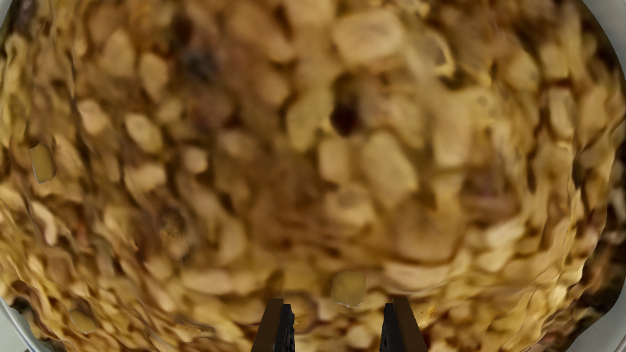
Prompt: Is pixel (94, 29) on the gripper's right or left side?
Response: left

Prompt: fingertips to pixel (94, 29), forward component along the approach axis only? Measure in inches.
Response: 0.5

